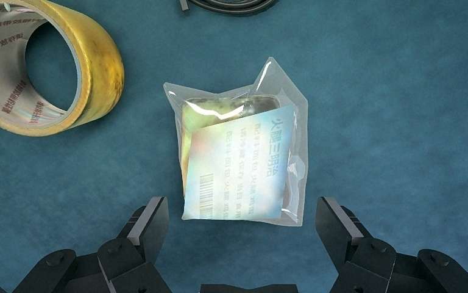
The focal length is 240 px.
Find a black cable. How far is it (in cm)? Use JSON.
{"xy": [222, 4], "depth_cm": 18.3}
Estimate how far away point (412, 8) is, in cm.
19.0
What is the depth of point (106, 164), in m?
0.232
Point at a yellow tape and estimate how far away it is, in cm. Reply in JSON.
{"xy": [89, 57], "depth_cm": 15.8}
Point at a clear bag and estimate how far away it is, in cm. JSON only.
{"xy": [248, 152], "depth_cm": 17.7}
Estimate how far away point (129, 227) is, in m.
0.112
